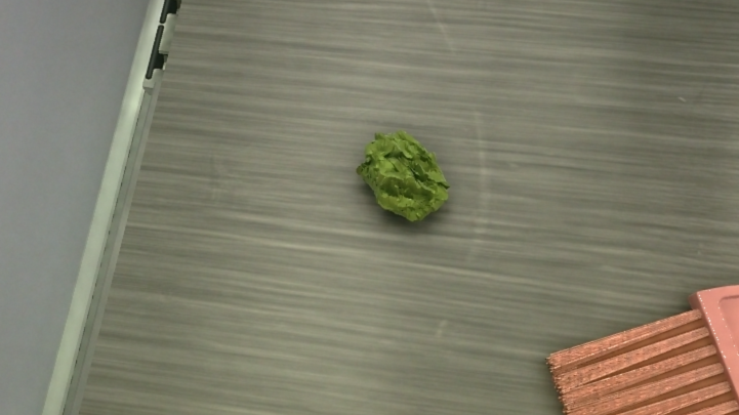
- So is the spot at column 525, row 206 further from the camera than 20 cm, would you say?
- yes
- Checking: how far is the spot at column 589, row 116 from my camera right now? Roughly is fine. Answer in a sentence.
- The spot at column 589, row 116 lies at roughly 30 cm from the camera.
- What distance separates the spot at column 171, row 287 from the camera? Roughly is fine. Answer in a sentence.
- From where the picture was taken, the spot at column 171, row 287 is about 29 cm away.
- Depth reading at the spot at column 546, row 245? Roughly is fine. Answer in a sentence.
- The photo places the spot at column 546, row 245 at a depth of 29 cm.
